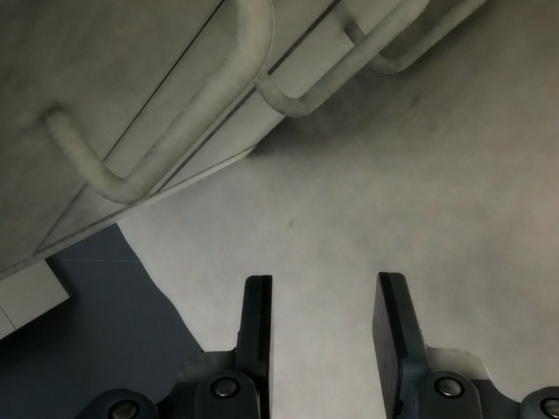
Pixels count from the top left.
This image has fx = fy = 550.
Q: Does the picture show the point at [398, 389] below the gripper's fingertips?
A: Yes.
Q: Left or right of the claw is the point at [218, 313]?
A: Left for the point at [218, 313].
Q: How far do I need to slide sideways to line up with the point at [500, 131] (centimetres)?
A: 9.9 cm right.
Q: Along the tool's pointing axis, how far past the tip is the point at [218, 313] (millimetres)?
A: Still 254 mm.
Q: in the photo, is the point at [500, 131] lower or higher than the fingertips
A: In the photo, the point at [500, 131] appears higher than the fingertips.
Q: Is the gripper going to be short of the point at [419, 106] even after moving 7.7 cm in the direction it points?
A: yes
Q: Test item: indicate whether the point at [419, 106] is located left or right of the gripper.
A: Easy: right.
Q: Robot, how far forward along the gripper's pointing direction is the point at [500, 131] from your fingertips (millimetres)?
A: About 155 mm along the axis.
